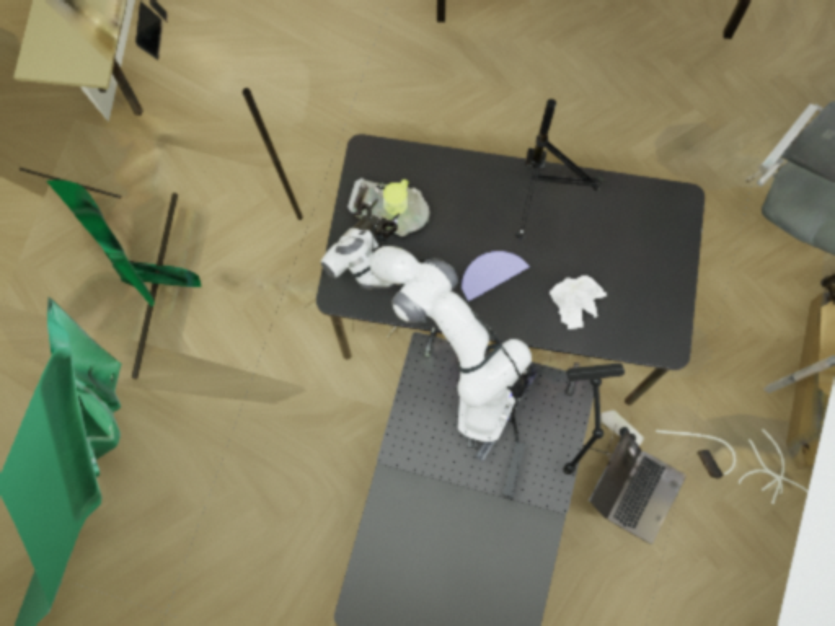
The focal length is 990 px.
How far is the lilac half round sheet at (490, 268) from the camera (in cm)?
357.0
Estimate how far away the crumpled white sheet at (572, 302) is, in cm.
353.6
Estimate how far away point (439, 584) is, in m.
3.185
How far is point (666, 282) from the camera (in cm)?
346.9
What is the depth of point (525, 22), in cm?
458.8
